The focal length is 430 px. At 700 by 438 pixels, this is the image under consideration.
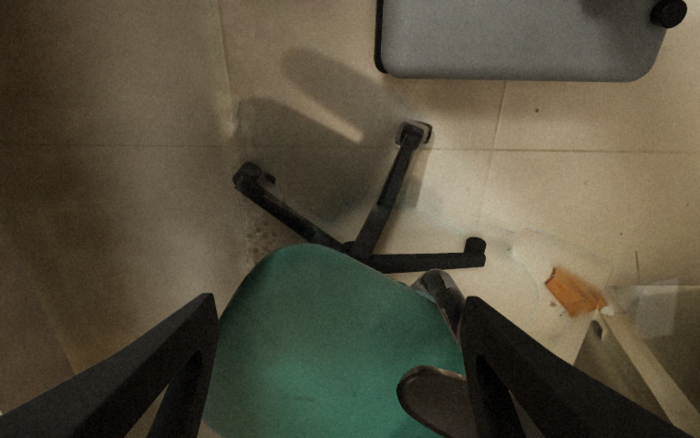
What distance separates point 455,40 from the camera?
2.273 feet

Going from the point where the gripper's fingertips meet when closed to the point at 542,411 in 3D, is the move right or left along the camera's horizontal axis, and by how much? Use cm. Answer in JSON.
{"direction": "right", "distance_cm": 3.6}

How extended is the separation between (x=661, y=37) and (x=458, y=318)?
1.900 ft

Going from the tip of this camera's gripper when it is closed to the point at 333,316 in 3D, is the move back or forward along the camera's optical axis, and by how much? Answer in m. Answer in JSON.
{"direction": "forward", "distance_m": 0.504}

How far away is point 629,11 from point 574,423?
816 mm

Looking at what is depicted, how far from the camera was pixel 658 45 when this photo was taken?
70.4 cm

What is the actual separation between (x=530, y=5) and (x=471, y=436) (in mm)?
624

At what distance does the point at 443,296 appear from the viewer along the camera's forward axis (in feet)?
2.012

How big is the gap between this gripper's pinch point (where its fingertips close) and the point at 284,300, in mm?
530

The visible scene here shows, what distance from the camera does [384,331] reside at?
63.5cm

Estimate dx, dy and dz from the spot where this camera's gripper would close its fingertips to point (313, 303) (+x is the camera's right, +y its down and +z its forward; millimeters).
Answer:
(-51, 98, 504)

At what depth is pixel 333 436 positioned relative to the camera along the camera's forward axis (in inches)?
29.35

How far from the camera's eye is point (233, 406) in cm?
73.2

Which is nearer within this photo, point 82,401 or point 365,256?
point 82,401

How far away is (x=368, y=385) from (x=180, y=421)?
627mm

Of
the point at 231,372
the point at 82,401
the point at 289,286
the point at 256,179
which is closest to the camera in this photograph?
the point at 82,401

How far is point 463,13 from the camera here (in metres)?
0.672

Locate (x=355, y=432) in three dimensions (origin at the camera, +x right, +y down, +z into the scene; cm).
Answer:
(1.0, 37.1, 74.1)

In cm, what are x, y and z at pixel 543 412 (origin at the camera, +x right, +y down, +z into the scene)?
(3.3, 3.3, 7.3)

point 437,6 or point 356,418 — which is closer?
point 437,6

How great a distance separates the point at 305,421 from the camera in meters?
0.721

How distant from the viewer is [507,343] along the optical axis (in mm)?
86

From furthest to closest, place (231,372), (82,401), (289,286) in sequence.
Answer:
(231,372), (289,286), (82,401)

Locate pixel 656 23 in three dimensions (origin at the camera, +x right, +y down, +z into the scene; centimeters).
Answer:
(47.9, -30.6, 66.5)

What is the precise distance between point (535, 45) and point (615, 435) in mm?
760

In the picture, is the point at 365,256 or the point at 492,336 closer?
the point at 492,336

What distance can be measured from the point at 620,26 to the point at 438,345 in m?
0.585
